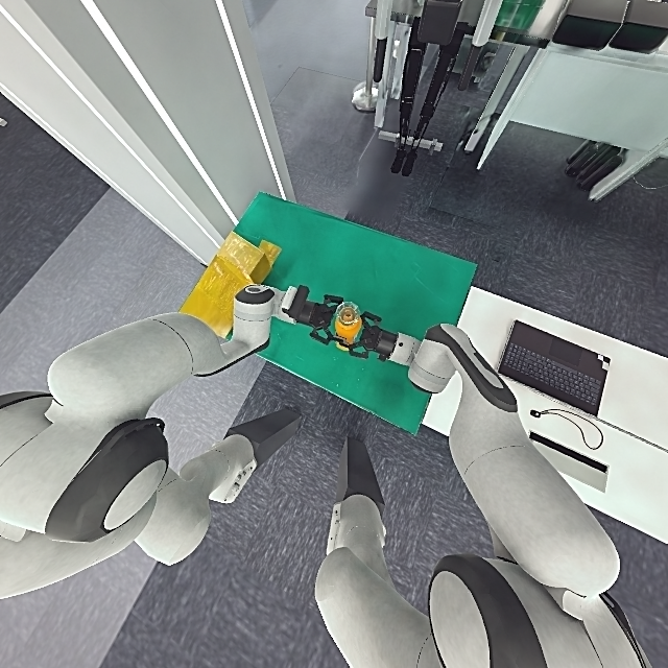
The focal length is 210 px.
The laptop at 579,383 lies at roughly 78.5 centimetres from the camera.
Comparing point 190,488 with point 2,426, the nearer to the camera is point 2,426.
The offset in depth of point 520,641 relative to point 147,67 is -43.8 centimetres.
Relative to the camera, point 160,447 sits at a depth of 25.6 centimetres.
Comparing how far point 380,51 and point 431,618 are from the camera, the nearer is point 431,618.
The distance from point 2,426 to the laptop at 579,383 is 140.1 centimetres.
